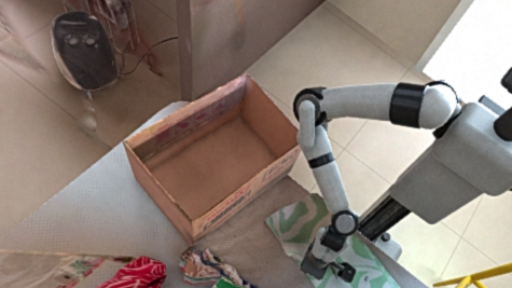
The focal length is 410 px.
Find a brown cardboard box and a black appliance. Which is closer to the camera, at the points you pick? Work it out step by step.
Brown cardboard box: pixel (223, 150), depth ≈ 128.4 cm
Black appliance: pixel (71, 31), depth ≈ 186.0 cm
Comparison: 128.4 < 186.0
Closer to the camera: brown cardboard box
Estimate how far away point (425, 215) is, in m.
1.19
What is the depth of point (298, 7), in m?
2.47
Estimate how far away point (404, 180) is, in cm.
113.3
